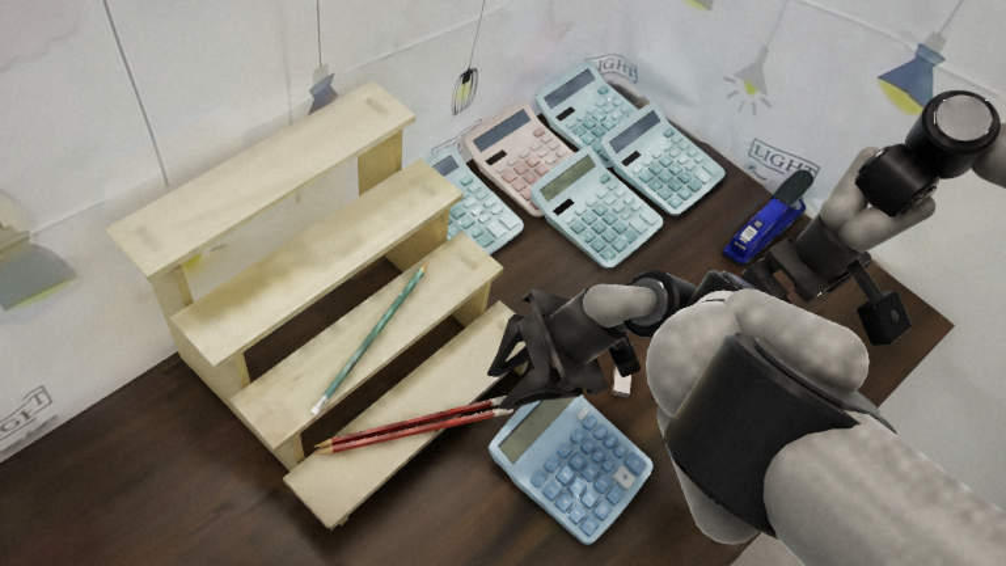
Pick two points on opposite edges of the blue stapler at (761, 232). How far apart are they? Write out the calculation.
Physical span ~ 16.4 cm
Endpoints: (733, 263), (813, 176)
Span in the image = sqrt((813 - 733)**2 + (263 - 176)**2) = 118 px
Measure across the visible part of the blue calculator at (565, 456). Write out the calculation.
Physical span ~ 15.3 cm
Endpoints: (517, 411), (623, 509)
Span in the image = sqrt((623 - 517)**2 + (509 - 411)**2) = 144 px
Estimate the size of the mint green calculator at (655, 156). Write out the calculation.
Physical span ~ 15.4 cm
Endpoints: (620, 122), (698, 198)
Span in the image = sqrt((698 - 620)**2 + (198 - 122)**2) = 109 px
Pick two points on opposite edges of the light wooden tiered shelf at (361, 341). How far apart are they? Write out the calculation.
Physical span ~ 34.1 cm
Endpoints: (246, 149), (425, 446)
Span in the image = sqrt((425 - 246)**2 + (446 - 149)**2) = 347 px
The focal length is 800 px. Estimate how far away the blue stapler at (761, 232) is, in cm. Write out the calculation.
Depth = focal length * physical span / span in the image = 800 * 16.4 / 118 = 111.2 cm
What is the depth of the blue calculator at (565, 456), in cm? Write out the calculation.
Depth = focal length * physical span / span in the image = 800 * 15.3 / 144 = 85.0 cm
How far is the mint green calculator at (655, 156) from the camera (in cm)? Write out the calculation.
Depth = focal length * physical span / span in the image = 800 * 15.4 / 109 = 113.0 cm
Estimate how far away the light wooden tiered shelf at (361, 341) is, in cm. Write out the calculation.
Depth = focal length * physical span / span in the image = 800 * 34.1 / 347 = 78.6 cm
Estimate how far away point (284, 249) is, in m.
0.785
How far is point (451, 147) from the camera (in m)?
1.078
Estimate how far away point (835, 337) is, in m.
0.357
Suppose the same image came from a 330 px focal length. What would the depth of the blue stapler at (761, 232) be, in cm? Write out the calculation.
Depth = focal length * physical span / span in the image = 330 * 16.4 / 118 = 45.9 cm
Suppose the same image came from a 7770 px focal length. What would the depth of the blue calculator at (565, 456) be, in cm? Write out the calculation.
Depth = focal length * physical span / span in the image = 7770 * 15.3 / 144 = 825.6 cm
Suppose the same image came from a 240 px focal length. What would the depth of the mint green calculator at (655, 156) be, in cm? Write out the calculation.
Depth = focal length * physical span / span in the image = 240 * 15.4 / 109 = 33.9 cm
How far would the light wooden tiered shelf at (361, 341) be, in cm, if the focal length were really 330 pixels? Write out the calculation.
Depth = focal length * physical span / span in the image = 330 * 34.1 / 347 = 32.4 cm
